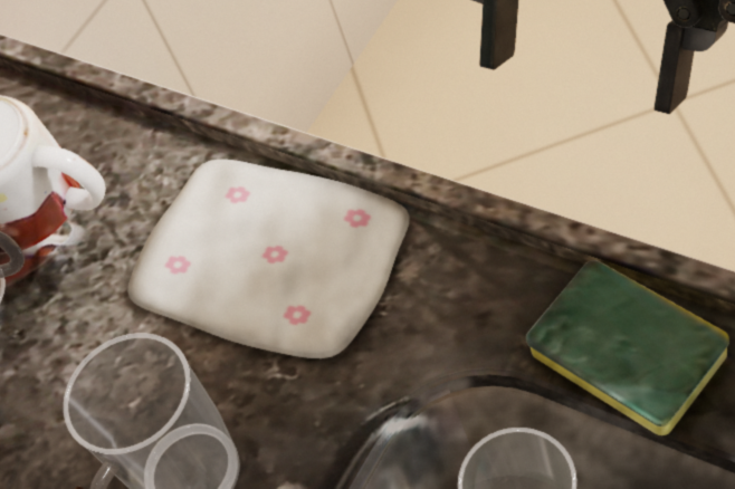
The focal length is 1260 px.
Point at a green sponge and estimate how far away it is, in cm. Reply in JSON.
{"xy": [671, 357], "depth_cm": 80.7}
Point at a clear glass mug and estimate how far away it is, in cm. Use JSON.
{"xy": [116, 389], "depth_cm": 82.4}
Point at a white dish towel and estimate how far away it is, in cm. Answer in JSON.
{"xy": [294, 298], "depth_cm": 92.1}
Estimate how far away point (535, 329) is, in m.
0.84
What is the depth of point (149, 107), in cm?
105.6
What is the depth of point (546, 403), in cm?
86.0
